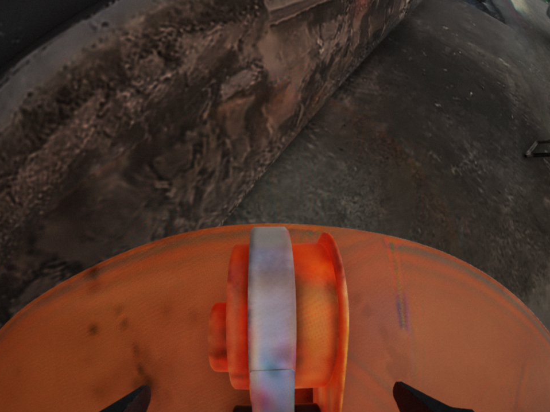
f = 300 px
To point straight at pixel (x=208, y=245), the robot's hand shifts in its camera picture up.
Depth-wise, along the approach, pixel (x=208, y=245) lies in front of the fingers by 13 cm.
To aim directly at pixel (x=320, y=337), the end effector must shift, in its own camera frame, up.
The horizontal offset in the image from the tool tip to pixel (x=208, y=245) is 5 cm to the left.
